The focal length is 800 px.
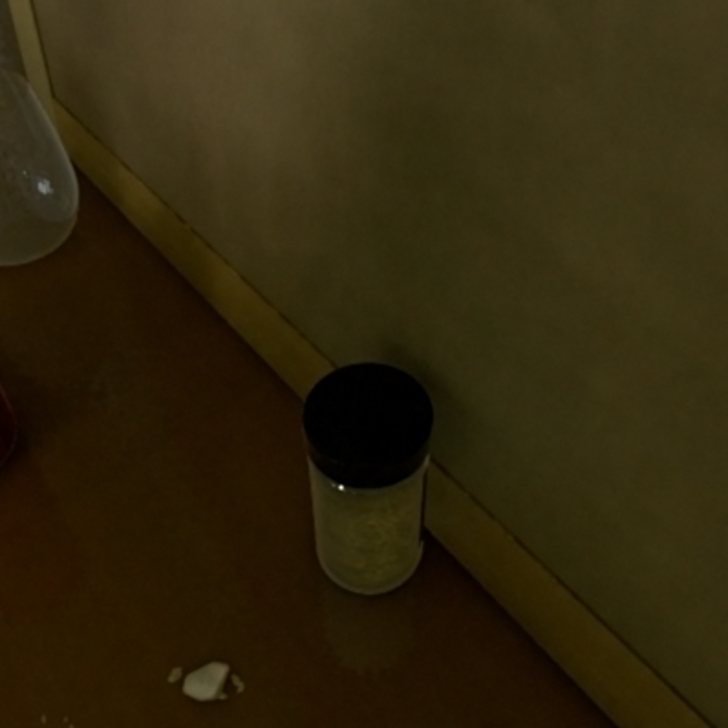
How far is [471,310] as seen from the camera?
25.4cm

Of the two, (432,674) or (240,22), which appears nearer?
(240,22)

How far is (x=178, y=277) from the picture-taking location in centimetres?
45.2

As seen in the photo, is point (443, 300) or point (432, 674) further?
point (432, 674)

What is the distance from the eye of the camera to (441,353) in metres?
0.279

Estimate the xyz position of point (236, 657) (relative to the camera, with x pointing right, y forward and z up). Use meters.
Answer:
(-0.048, 0.316, -0.108)

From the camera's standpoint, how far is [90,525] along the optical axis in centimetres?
35.2

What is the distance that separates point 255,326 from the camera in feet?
1.300

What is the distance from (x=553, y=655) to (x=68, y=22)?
39.1 centimetres

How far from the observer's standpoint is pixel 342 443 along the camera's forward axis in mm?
268

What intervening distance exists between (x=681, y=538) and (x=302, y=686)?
0.153m

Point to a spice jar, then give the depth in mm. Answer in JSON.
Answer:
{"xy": [375, 524], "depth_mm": 289}

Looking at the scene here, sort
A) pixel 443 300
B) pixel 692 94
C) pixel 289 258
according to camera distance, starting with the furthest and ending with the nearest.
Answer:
1. pixel 289 258
2. pixel 443 300
3. pixel 692 94

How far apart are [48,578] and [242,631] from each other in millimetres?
84

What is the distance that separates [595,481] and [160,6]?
10.15 inches

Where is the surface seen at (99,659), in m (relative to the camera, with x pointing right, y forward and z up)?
(-0.099, 0.316, -0.109)

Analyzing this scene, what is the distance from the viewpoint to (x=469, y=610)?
327 millimetres

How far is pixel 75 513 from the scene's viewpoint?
1.167ft
